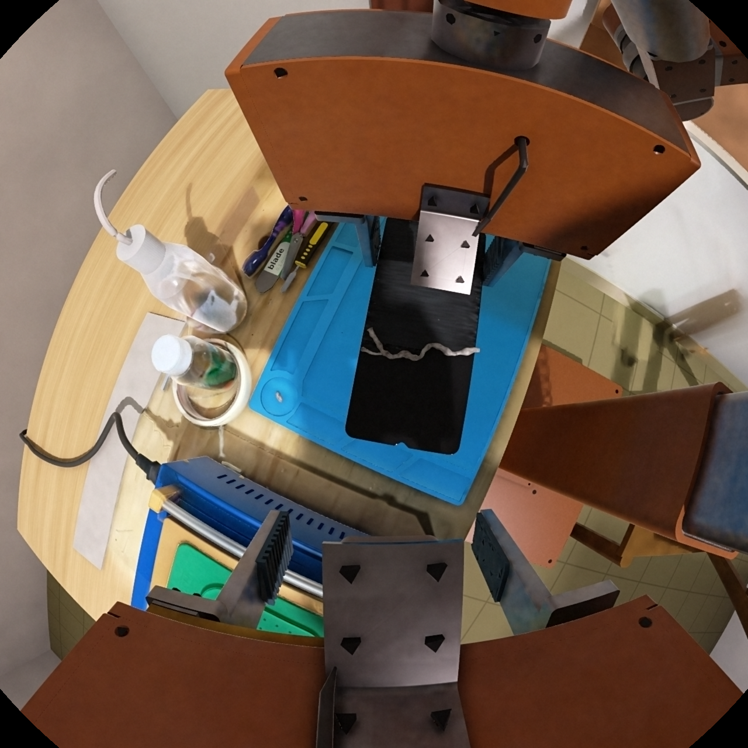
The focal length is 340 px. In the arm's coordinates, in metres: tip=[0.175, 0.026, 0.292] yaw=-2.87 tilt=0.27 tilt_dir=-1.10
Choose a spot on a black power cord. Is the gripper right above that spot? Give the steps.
Black power cord: at (118, 418)
Going straight down, the gripper lands at: (387, 473)
Gap right in the picture ≈ -0.317 m
Gap up in the picture ≈ 0.046 m
Picture right, in the arm's axes = (cos(yaw), sin(yaw)) = (cos(-2.87), sin(-2.87)) = (-0.963, -0.268)
Picture up, in the arm's axes = (-sin(yaw), cos(yaw)) = (0.268, -0.963)
Move = gap right * picture right + gap up * picture up = -0.317 * (-0.963, -0.268) + 0.046 * (0.268, -0.963) = (0.318, 0.041) m
Goal = tip + move = (0.175, 0.026) + (0.318, 0.041) = (0.493, 0.067) m
Distance to move = sqrt(0.318^2 + 0.041^2) = 0.321 m
Lined up (within 0.02 m)? 0.321 >= 0.02, so no
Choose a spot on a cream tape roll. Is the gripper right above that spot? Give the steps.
Cream tape roll: at (202, 421)
Going straight down, the gripper lands at: (387, 473)
Gap right in the picture ≈ -0.207 m
Gap up in the picture ≈ 0.049 m
Picture right, in the arm's axes = (cos(yaw), sin(yaw)) = (cos(-2.87), sin(-2.87)) = (-0.963, -0.268)
Picture up, in the arm's axes = (-sin(yaw), cos(yaw)) = (0.268, -0.963)
Move = gap right * picture right + gap up * picture up = -0.207 * (-0.963, -0.268) + 0.049 * (0.268, -0.963) = (0.212, 0.008) m
Goal = tip + move = (0.175, 0.026) + (0.212, 0.008) = (0.387, 0.034) m
Distance to move = sqrt(0.212^2 + 0.008^2) = 0.212 m
Lined up (within 0.02 m)? 0.212 >= 0.02, so no
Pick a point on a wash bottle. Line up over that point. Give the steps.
Wash bottle: at (191, 279)
Going straight down, the gripper lands at: (387, 473)
Gap right in the picture ≈ -0.172 m
Gap up in the picture ≈ 0.173 m
Picture right, in the arm's axes = (cos(yaw), sin(yaw)) = (cos(-2.87), sin(-2.87)) = (-0.963, -0.268)
Picture up, in the arm's axes = (-sin(yaw), cos(yaw)) = (0.268, -0.963)
Move = gap right * picture right + gap up * picture up = -0.172 * (-0.963, -0.268) + 0.173 * (0.268, -0.963) = (0.212, -0.121) m
Goal = tip + move = (0.175, 0.026) + (0.212, -0.121) = (0.387, -0.095) m
Distance to move = sqrt(0.212^2 + (-0.121)^2) = 0.244 m
Lined up before the move (within 0.02 m)? 0.244 >= 0.02, so no
